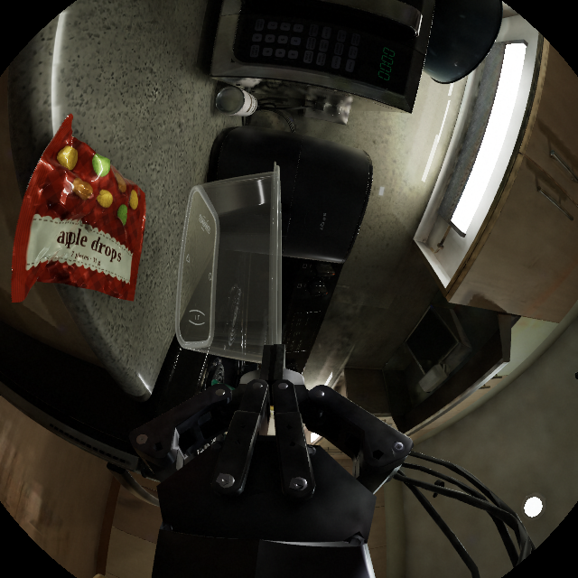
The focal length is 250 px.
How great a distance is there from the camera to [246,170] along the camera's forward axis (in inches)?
15.01

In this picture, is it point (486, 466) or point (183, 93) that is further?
point (486, 466)

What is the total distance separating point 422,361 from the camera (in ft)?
3.259

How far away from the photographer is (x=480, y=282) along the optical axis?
1.613 ft

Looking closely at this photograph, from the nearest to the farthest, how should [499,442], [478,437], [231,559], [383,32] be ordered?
[231,559] → [383,32] → [499,442] → [478,437]

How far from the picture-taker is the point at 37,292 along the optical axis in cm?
18.7

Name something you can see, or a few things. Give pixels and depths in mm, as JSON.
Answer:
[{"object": "cabinet door", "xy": [530, 265], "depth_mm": 440}, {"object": "red sachet", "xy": [91, 246], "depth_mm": 122}, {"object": "white can", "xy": [229, 103], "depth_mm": 313}, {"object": "clear plastic container", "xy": [210, 267], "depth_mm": 181}]

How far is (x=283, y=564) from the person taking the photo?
31 mm

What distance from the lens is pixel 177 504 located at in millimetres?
59

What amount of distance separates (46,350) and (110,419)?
0.196 metres

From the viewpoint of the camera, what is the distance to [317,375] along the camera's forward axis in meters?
1.320

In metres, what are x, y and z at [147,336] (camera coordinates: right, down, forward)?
(-0.172, 0.058, 0.263)

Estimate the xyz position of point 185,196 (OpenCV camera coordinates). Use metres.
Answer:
(-0.147, -0.131, 0.313)

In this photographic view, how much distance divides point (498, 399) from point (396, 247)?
123.5 cm

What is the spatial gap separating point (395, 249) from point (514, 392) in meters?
1.180

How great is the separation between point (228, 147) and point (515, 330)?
1021 mm

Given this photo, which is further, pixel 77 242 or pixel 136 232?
pixel 136 232

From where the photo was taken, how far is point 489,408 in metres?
1.051
